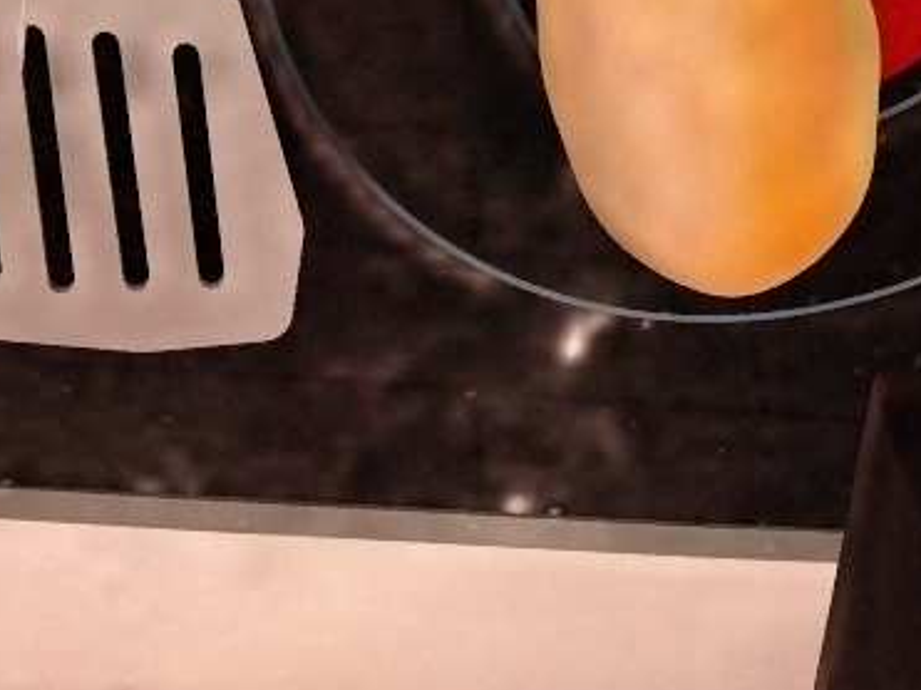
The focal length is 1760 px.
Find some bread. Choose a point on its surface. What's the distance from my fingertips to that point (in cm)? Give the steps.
Where the fingertips would meet: pixel (297, 551), depth ≈ 8.5 cm
Bread: pixel (723, 165), depth ≈ 15.9 cm
Forward = object depth - fingertip depth = 15.9 - 8.5 = 7.4 cm
Right of the fingertips ≈ 3.4 cm
Down from the fingertips ≈ -2.5 cm
Straight-line distance = sqrt(forward^2 + right^2 + down^2) = sqrt(7.4^2 + 3.4^2 + (-2.5)^2) = 8.5 cm
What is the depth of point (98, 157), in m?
0.174
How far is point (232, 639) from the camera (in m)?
0.239
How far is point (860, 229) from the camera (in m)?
0.199
